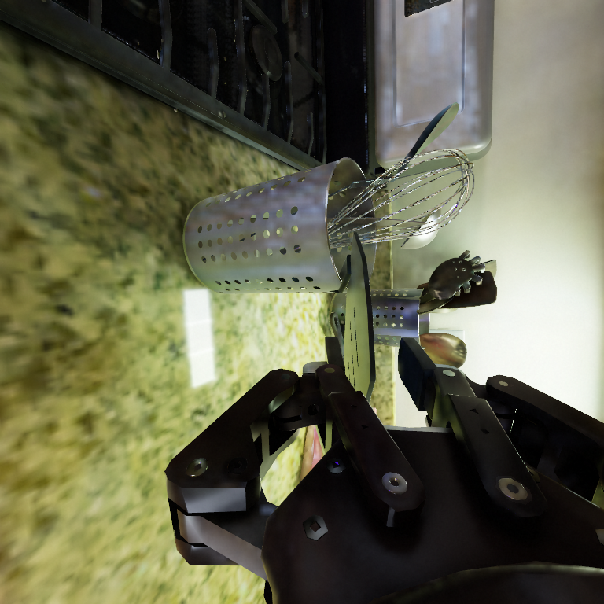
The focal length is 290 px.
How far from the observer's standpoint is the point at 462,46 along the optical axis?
1.413ft

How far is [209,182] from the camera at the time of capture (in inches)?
13.67

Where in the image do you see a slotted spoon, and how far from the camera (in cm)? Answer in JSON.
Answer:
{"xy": [449, 111], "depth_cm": 27.8}

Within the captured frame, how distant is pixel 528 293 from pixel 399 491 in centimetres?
62.7

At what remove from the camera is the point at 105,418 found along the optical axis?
25.7 centimetres

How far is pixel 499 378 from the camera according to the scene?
0.370 feet

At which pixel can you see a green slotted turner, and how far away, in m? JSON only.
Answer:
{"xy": [362, 322], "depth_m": 0.162}

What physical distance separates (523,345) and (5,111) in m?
0.756

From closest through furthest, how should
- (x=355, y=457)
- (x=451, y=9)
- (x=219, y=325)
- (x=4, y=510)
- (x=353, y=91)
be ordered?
(x=355, y=457)
(x=4, y=510)
(x=219, y=325)
(x=451, y=9)
(x=353, y=91)

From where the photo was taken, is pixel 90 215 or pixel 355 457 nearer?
pixel 355 457

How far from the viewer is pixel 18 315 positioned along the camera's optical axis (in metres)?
0.208

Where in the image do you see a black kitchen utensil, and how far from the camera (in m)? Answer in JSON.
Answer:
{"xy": [454, 270], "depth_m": 0.480}

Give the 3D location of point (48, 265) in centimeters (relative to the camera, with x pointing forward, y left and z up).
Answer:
(22.2, 19.7, 2.8)

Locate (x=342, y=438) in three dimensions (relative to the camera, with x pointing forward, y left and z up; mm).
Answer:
(82, -12, -39)

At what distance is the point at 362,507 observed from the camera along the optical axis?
65 mm

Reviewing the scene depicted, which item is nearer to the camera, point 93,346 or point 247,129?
point 93,346

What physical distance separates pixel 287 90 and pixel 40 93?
1.059ft

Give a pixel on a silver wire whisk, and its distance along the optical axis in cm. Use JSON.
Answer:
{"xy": [460, 168], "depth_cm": 28.3}

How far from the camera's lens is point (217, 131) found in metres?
0.356

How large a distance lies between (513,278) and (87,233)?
2.170ft

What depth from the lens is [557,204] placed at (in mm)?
501
